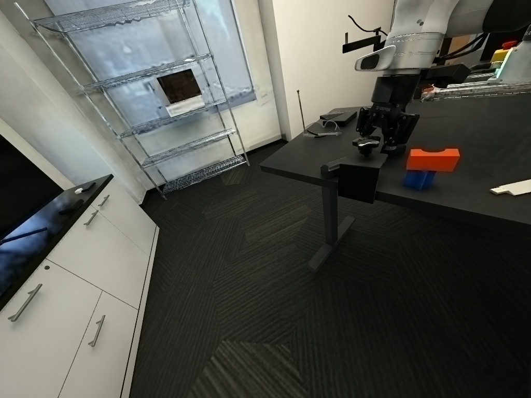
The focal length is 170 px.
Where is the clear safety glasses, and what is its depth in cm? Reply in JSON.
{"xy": [313, 126], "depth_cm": 68.9}
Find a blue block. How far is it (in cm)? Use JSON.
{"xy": [414, 181], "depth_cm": 32.5}
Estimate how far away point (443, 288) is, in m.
0.866
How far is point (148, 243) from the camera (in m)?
1.521
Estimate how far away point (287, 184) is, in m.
1.945
